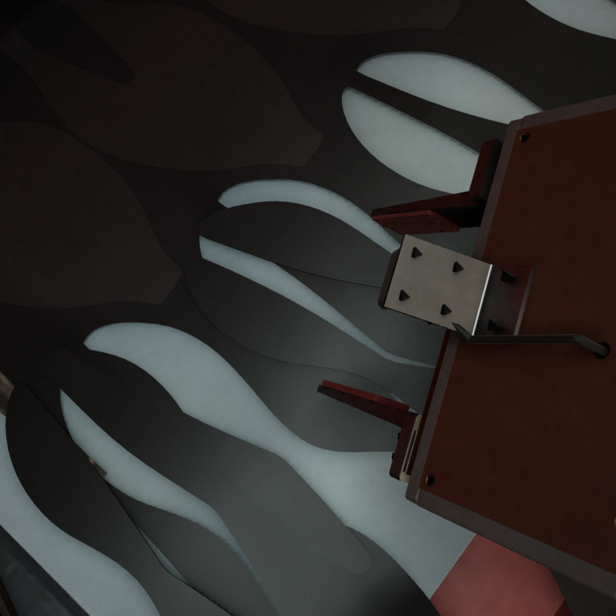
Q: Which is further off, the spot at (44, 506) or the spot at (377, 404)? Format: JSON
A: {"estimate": "spot at (44, 506)"}
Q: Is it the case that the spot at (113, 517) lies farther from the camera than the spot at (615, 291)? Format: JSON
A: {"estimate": true}
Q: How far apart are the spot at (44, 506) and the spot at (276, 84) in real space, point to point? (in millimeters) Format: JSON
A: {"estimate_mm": 289}
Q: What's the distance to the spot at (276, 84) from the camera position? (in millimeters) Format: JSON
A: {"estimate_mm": 406}
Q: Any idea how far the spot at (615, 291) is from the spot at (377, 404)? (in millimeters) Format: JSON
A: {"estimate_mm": 114}
